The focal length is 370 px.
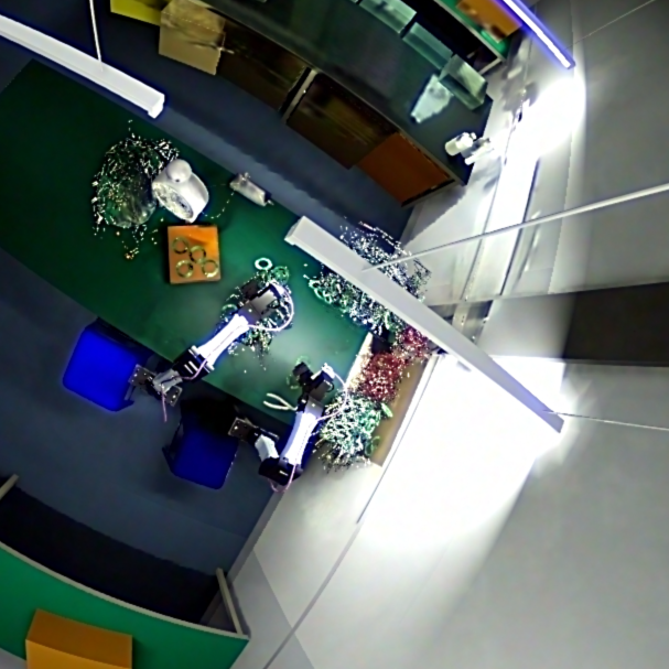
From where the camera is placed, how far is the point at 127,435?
1937 millimetres

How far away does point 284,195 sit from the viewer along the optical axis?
2.325 m

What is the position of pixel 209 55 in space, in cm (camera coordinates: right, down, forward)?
(-80.0, -183.0, 187.9)

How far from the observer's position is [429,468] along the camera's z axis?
1.376m

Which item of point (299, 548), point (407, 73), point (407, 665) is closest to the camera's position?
point (407, 665)

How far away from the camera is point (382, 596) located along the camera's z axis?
45.84 inches

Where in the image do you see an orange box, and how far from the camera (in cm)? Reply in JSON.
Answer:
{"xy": [208, 237], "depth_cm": 137.1}

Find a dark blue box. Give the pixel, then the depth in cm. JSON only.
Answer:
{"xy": [193, 454], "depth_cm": 168.6}

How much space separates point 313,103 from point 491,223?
1.287 meters

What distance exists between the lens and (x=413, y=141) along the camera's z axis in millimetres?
1960

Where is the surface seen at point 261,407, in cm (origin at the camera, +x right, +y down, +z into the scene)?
(-30.3, 30.9, 153.7)

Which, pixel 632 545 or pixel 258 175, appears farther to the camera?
pixel 258 175

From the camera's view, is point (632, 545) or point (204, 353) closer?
point (632, 545)

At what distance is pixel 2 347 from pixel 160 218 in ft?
4.595

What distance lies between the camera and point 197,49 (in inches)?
71.81

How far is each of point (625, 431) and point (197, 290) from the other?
1.550 metres

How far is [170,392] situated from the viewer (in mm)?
1359

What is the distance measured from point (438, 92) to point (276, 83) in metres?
1.070

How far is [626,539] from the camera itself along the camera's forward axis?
63.4 centimetres
